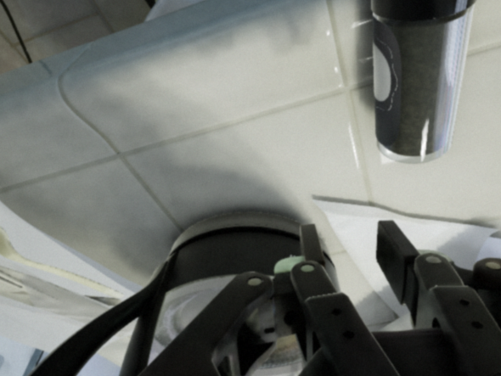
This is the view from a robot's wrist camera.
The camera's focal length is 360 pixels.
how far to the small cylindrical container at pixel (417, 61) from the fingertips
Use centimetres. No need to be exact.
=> The gap is 9 cm.
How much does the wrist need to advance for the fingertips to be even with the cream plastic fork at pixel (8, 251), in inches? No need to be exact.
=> Still 4 in.
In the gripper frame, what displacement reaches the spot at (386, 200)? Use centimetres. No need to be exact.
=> Go 5 cm to the right, 2 cm down and 11 cm forward.
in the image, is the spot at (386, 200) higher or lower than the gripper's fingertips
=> The spot at (386, 200) is higher in the image.
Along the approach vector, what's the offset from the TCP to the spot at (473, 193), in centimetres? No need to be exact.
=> 10 cm in the pointing direction.
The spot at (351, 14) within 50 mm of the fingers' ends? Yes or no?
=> no
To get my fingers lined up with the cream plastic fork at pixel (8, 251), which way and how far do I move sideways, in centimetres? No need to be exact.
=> From here, 24 cm to the left.
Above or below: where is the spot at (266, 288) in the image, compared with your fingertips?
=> The spot at (266, 288) appears below the fingertips in the image.
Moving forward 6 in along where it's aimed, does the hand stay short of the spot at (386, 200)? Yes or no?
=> no
